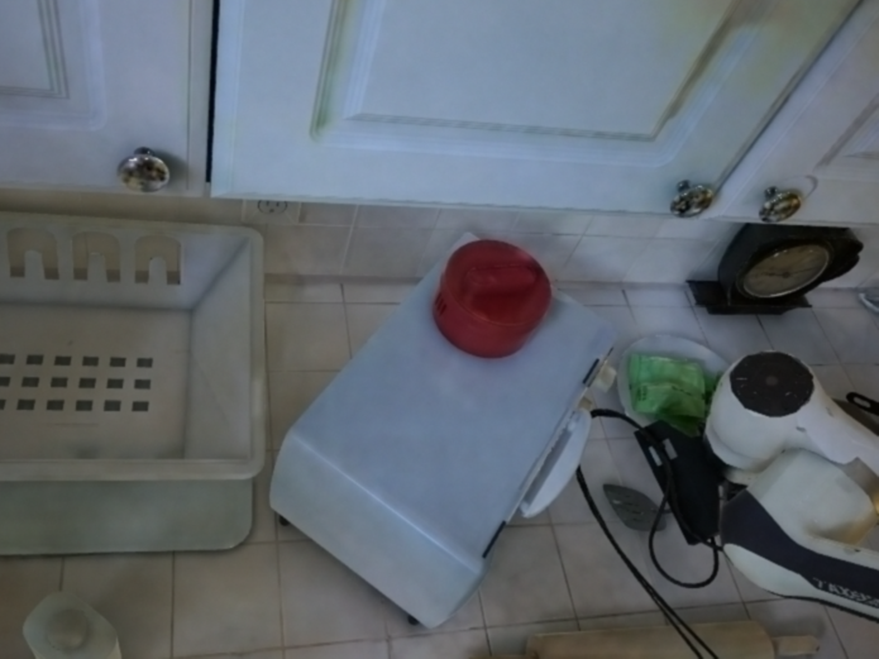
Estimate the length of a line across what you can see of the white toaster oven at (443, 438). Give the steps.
True size ≈ 38.9 cm
Opposite edges: (340, 561), (565, 294)
Size in pixels = sqrt((565 - 340)^2 + (561 - 294)^2) = 349 px
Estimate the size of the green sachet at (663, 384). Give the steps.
True size ≈ 10.0 cm
Opposite edges: (628, 382), (704, 388)
Size in pixels = sqrt((704 - 628)^2 + (388 - 382)^2) = 76 px
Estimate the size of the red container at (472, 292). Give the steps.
True size ≈ 13.2 cm
Opposite edges: (473, 355), (510, 244)
Size in pixels = sqrt((510 - 473)^2 + (355 - 244)^2) = 117 px
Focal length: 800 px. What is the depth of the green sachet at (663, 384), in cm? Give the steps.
Distance from the camera = focal length * true size / size in pixels = 800 * 10.0 / 76 = 105.3 cm
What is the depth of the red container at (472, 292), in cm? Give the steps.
Distance from the camera = focal length * true size / size in pixels = 800 * 13.2 / 117 = 90.3 cm
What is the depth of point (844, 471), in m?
0.700
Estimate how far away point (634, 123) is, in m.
0.534
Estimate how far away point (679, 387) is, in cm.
108.2
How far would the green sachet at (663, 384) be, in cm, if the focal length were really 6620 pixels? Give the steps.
Distance from the camera = focal length * true size / size in pixels = 6620 * 10.0 / 76 = 871.1 cm
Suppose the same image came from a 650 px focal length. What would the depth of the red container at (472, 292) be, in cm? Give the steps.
Distance from the camera = focal length * true size / size in pixels = 650 * 13.2 / 117 = 73.3 cm
